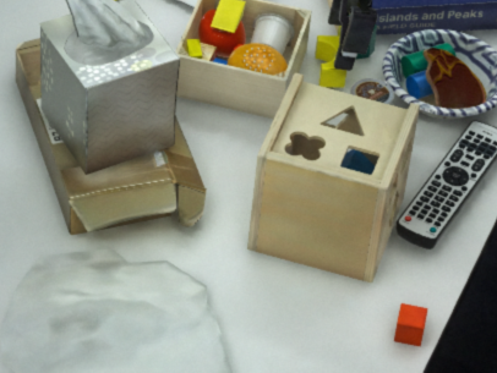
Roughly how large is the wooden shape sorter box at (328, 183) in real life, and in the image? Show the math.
Actual span ~ 19.0 cm
Opposite edges: (307, 266), (351, 94)
Span in pixels = sqrt((351 - 307)**2 + (266 - 94)**2) = 178 px
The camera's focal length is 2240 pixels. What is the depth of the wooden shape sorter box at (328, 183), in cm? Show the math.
Distance = focal length * actual span / span in pixels = 2240 * 19.0 / 178 = 239.1 cm
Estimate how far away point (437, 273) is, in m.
2.41
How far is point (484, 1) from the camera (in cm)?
268.7
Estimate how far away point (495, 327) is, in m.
3.38
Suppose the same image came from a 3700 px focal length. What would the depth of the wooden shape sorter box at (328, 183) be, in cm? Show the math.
Distance = focal length * actual span / span in pixels = 3700 * 19.0 / 178 = 394.9 cm
